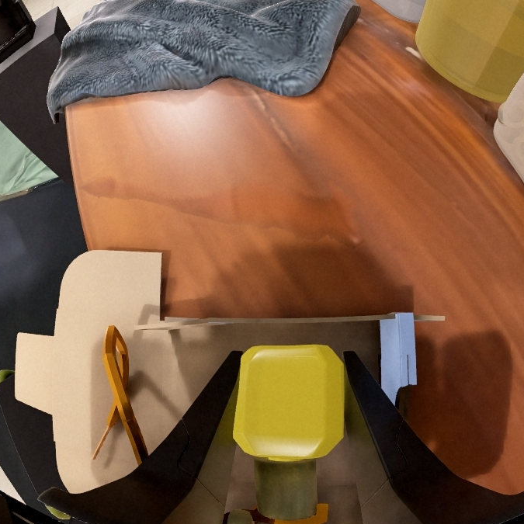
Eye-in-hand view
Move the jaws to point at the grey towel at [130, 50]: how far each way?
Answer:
left by 11.9 cm and up by 12.4 cm
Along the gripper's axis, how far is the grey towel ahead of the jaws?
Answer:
roughly 15.2 cm
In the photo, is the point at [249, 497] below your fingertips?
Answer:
yes
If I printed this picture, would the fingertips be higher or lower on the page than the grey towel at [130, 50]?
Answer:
lower
